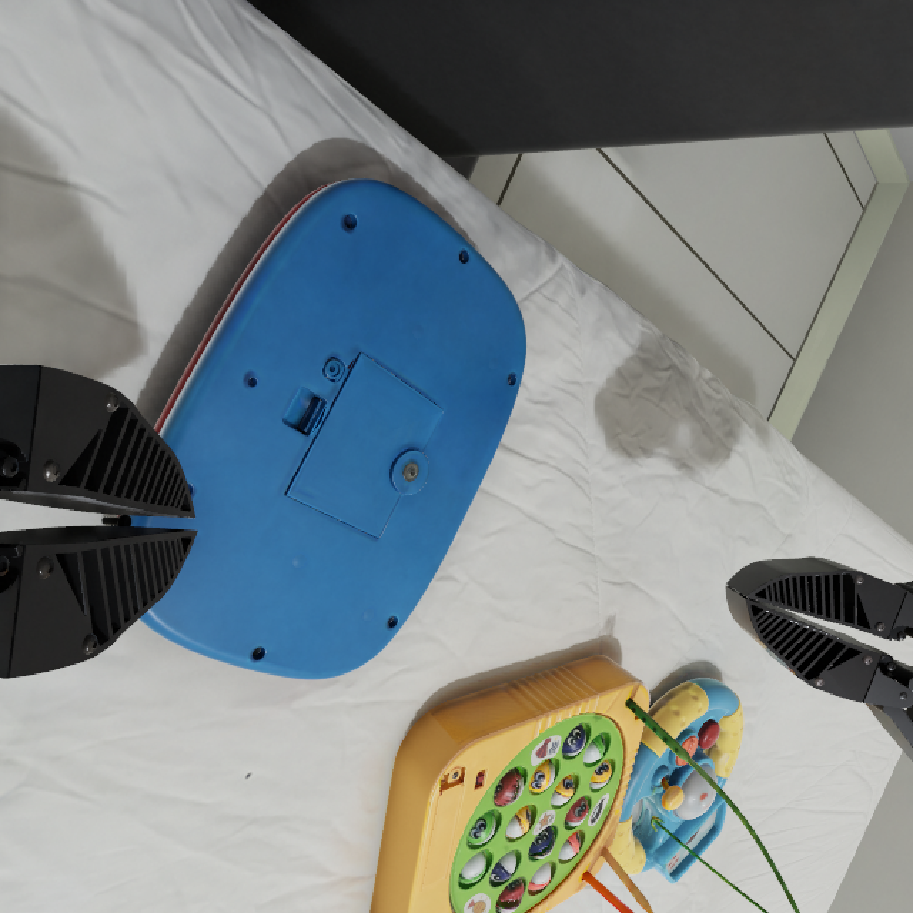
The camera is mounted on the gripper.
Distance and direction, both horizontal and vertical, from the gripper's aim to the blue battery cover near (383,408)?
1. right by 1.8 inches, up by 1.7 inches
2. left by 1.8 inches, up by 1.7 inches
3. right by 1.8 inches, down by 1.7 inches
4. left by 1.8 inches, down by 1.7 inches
1.
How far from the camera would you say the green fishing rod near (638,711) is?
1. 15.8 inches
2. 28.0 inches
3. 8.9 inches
1.
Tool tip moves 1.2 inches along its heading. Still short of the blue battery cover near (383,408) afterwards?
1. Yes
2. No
1.
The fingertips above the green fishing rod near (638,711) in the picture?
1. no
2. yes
2.
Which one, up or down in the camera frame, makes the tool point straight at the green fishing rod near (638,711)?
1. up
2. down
2.
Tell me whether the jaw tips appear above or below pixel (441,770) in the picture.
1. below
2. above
2.
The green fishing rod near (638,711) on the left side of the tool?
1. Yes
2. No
2.
